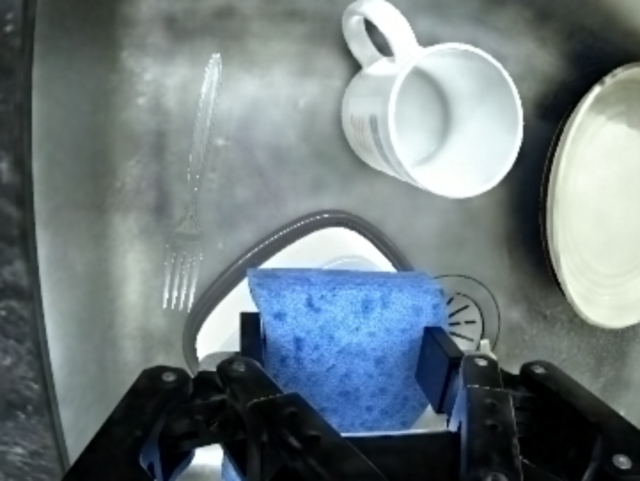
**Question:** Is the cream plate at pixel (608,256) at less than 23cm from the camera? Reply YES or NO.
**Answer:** NO

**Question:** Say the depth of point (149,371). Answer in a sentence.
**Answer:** That's 10.7cm.

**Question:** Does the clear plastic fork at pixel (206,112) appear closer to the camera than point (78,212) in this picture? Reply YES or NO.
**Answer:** NO

